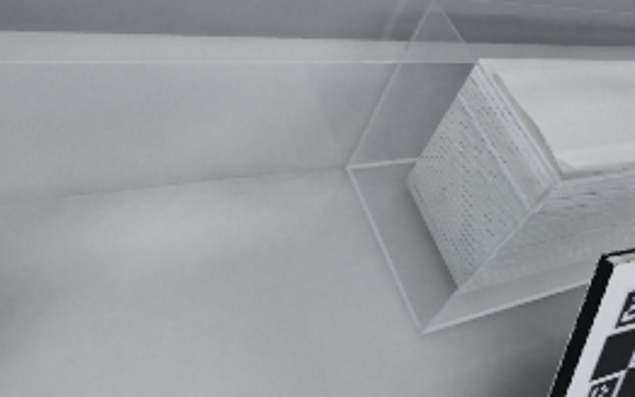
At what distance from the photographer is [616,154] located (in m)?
0.313

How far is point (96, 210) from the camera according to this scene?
356mm

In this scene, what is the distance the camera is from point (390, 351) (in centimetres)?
35.1

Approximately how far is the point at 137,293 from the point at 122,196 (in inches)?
2.49

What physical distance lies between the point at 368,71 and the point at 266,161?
93 millimetres

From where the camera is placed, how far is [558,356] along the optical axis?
1.245ft

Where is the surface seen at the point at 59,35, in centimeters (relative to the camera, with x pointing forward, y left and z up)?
(28.5, 11.8, 7.7)

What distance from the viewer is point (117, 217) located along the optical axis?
0.357 metres

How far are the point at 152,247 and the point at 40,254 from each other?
0.175ft

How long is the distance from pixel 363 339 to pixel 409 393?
0.128 feet

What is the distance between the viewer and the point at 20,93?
285 millimetres

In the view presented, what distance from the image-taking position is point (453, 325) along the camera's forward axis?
0.373m

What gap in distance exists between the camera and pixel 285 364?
33.2 cm

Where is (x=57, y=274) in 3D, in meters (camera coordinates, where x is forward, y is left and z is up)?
(0.330, 0.130, -0.036)

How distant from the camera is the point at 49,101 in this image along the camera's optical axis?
293mm

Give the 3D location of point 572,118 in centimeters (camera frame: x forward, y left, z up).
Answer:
(31.4, -14.7, 4.6)
